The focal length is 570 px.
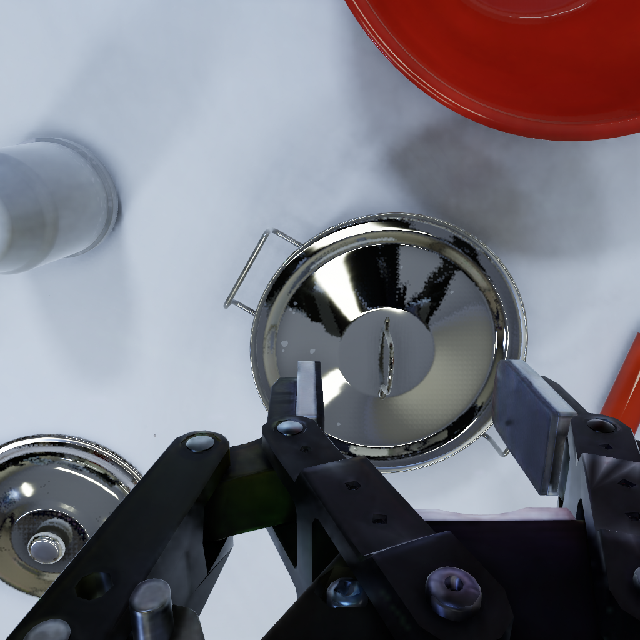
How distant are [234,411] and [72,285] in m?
0.087

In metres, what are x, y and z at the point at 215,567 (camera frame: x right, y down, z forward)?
(-0.020, 0.049, 0.111)

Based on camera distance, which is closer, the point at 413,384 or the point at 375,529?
the point at 375,529

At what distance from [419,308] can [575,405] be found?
0.072m

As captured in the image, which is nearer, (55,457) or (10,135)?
(10,135)

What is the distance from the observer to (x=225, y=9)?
206 millimetres

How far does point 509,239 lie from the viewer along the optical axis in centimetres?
23.6

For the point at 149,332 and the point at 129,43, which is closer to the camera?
the point at 129,43

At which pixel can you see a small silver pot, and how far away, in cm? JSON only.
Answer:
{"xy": [516, 293], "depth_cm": 20.2}

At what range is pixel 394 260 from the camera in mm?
199

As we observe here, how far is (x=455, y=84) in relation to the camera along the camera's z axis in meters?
0.167

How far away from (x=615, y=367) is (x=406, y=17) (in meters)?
0.176

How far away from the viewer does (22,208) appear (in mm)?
164

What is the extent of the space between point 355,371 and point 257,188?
0.271 feet

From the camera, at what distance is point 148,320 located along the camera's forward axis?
0.242 metres

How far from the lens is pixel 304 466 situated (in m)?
0.106

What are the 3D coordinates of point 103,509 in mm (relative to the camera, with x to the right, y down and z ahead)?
(-98, 86, 257)

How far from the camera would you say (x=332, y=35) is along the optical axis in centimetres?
21.0
